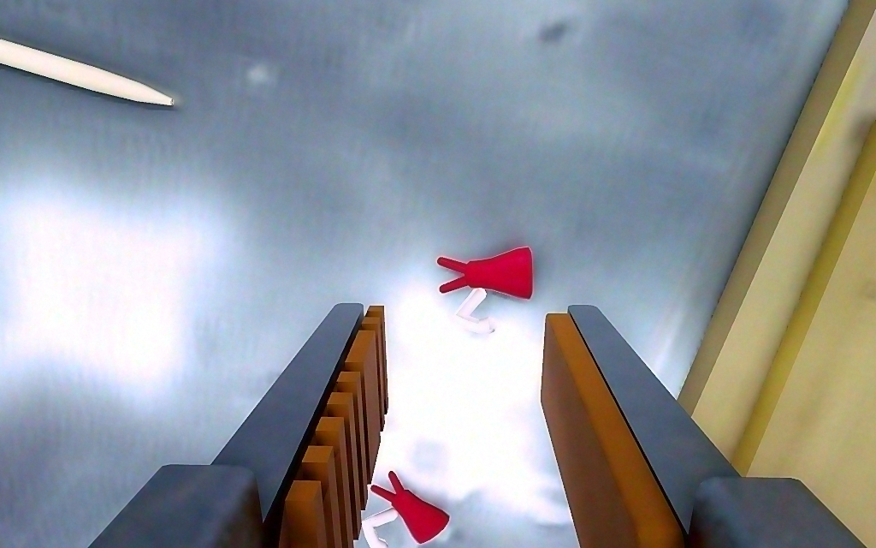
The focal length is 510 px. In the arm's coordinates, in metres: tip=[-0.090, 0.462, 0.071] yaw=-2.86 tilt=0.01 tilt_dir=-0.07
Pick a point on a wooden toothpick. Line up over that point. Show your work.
Wooden toothpick: pixel (13, 56)
Spot straight below the gripper: (464, 314)
Gap right in the image: about -0.066 m
Gap up in the image: about 0.040 m
Image right, in the arm's axes = (cos(yaw), sin(yaw)) = (cos(-2.86), sin(-2.86)) = (-0.961, -0.278)
Image up, in the arm's axes = (-sin(yaw), cos(yaw)) = (0.278, -0.961)
Move = gap right * image right + gap up * image up = -0.066 * (-0.961, -0.278) + 0.040 * (0.278, -0.961) = (0.075, -0.020) m
Target = tip + move = (-0.090, 0.462) + (0.075, -0.020) = (-0.015, 0.442) m
Length of the move = sqrt(0.075^2 + (-0.020)^2) = 0.078 m
Lined up before the move (within 0.02 m)? 0.078 >= 0.02, so no
